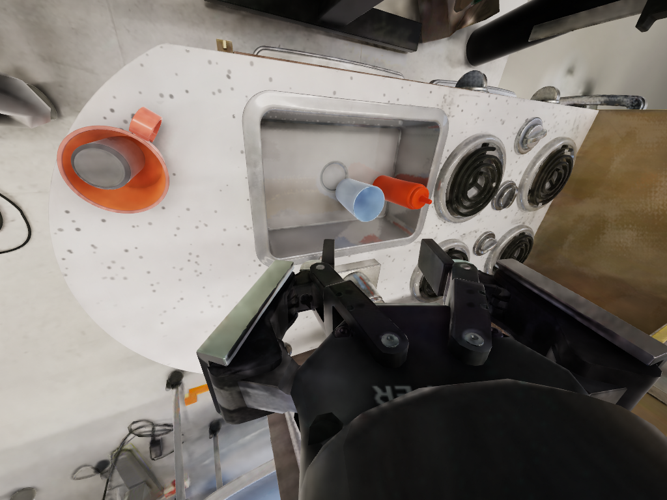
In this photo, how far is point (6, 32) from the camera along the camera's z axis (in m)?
0.46

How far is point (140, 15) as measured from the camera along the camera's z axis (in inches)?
20.47

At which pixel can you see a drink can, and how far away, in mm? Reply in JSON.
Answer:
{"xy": [113, 159], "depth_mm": 148}

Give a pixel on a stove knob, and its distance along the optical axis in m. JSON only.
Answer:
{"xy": [533, 137], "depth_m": 0.361}

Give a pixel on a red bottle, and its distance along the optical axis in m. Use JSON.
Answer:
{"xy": [400, 196], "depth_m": 0.325}

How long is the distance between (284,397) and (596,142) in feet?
2.15

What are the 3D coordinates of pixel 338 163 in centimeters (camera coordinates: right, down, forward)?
(0.7, -12.3, 34.3)

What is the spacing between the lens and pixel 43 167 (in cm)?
56.6

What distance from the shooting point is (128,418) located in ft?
3.29

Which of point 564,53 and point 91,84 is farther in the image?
point 564,53

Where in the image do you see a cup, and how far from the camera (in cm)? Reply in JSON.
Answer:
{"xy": [361, 195], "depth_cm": 36.4}

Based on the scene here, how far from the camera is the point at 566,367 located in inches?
3.04

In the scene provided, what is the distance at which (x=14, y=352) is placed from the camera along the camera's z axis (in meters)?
0.72

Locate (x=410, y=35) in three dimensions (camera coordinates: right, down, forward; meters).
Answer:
(0.229, -0.641, 0.718)

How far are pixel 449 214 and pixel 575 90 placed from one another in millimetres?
1519

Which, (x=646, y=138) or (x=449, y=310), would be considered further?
(x=646, y=138)

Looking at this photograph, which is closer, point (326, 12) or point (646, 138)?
point (646, 138)

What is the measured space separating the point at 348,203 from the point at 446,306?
240 mm

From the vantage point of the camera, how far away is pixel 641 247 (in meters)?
0.41

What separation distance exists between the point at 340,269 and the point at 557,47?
4.849 ft

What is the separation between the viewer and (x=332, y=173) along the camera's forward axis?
1.140 feet

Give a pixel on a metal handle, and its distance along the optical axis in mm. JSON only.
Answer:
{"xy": [606, 99], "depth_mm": 443}
